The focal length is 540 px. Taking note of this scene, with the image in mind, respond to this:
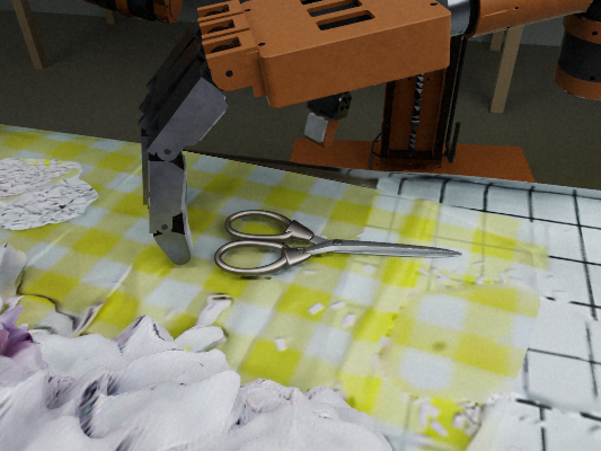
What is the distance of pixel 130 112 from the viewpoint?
7.490ft

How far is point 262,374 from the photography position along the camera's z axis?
1.131 feet

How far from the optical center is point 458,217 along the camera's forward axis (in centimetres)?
47.2

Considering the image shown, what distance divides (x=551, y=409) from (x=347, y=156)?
107.3cm

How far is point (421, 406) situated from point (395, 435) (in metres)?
0.03

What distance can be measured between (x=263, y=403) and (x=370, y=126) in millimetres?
1953

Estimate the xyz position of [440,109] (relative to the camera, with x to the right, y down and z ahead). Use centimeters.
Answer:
(30.3, -25.1, 117.0)

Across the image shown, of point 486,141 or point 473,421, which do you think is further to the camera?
point 486,141

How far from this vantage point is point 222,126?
7.097 feet

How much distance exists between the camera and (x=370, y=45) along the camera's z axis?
33.6cm

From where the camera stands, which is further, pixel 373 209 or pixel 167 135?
pixel 373 209

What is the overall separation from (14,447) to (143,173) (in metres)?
0.24

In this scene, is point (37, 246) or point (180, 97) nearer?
point (180, 97)

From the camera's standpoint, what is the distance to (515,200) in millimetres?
490

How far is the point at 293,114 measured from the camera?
2235mm

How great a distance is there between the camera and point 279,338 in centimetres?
36.8

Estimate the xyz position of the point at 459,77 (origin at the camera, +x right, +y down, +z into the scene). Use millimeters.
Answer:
(350, -327, 1191)
